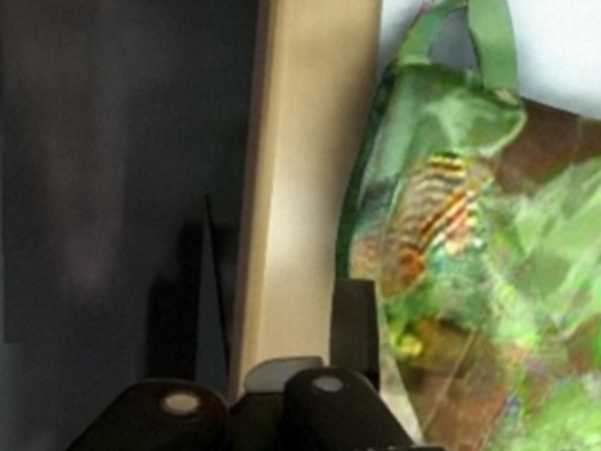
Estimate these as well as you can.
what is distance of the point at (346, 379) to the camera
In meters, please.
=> approximately 0.119m
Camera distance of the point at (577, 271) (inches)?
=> approximately 10.2in
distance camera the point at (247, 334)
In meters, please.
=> approximately 0.280m
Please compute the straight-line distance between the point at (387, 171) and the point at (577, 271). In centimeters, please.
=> approximately 6.8cm
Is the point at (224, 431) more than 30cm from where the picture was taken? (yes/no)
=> no
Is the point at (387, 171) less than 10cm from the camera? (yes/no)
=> no
